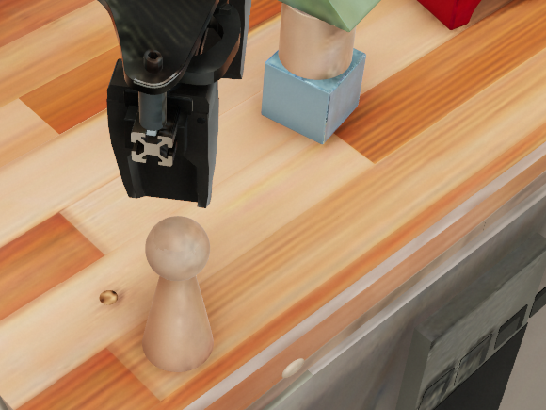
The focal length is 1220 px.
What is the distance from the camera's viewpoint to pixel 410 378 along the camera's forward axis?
0.554 m

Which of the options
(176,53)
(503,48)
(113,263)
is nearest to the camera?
(176,53)

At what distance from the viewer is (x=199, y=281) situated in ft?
1.441

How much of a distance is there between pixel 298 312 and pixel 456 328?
0.130m

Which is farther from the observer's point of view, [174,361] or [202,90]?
[174,361]

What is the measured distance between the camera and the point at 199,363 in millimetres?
413

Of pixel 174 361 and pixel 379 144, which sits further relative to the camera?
pixel 379 144

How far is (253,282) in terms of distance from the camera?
44.0 cm

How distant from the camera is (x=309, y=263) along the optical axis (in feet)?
1.469

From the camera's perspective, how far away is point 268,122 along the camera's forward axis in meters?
0.497

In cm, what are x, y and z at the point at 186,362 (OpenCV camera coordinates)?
(-2.9, 5.3, 41.0)

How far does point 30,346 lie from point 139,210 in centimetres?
7.2

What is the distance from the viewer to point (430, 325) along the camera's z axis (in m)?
0.533

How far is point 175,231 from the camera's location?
0.375m

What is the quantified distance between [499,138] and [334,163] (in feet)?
0.231

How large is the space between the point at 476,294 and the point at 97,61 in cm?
19.5

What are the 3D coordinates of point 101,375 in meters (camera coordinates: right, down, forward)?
(-0.058, 0.057, 0.410)
